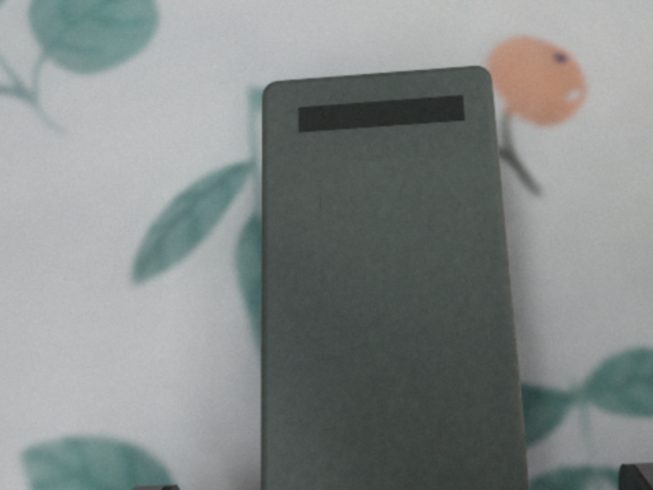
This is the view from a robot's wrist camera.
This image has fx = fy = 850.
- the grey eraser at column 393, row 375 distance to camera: 15.0 centimeters
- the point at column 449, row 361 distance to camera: 14.9 centimeters
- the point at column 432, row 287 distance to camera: 15.3 centimeters
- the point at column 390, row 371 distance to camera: 15.0 centimeters
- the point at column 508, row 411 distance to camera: 14.5 centimeters
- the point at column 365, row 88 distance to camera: 16.6 centimeters
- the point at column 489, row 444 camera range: 14.4 centimeters
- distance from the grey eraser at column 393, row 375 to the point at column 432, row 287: 1.7 centimeters
